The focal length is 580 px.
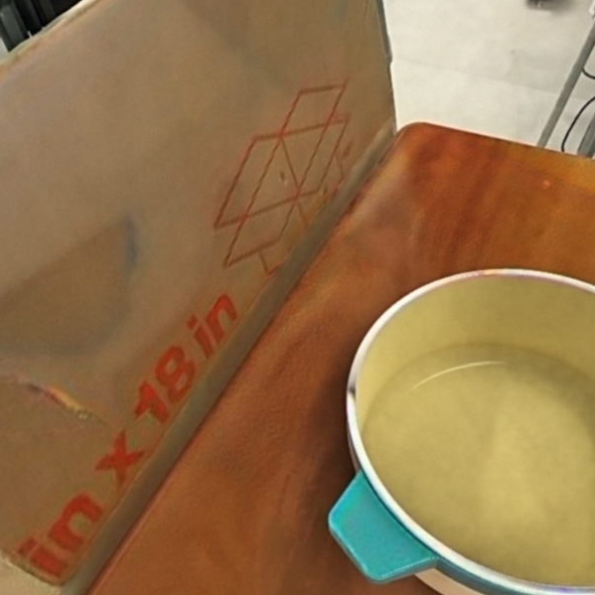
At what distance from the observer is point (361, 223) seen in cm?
35.0

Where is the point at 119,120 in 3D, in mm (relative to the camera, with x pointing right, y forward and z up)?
(-70, 231, 70)

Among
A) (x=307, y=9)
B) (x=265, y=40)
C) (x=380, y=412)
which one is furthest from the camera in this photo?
(x=307, y=9)

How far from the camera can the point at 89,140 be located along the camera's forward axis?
8.66 inches

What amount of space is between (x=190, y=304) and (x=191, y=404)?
5.8cm

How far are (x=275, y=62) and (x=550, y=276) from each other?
0.179 metres

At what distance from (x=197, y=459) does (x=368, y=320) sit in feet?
0.365

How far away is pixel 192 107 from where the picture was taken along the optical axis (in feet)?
0.873

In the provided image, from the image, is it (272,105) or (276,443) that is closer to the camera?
(276,443)

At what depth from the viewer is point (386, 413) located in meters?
0.267

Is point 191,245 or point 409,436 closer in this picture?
point 409,436

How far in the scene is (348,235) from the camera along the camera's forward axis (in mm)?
344

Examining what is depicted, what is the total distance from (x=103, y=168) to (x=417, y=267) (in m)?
0.175

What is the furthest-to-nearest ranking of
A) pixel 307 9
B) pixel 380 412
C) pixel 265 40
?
pixel 307 9, pixel 265 40, pixel 380 412

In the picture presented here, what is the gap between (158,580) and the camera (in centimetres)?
23.2

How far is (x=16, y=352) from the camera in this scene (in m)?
0.212

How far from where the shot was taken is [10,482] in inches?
8.61

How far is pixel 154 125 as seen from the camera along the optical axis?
9.77 inches

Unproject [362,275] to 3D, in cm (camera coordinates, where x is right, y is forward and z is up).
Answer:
(3.5, 32.4, 1.2)

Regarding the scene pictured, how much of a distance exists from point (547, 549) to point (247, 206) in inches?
8.39

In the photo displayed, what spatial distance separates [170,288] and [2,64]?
123 millimetres

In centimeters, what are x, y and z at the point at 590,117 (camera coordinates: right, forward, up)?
(76.9, 158.5, 47.3)

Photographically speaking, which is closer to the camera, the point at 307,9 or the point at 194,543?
the point at 194,543
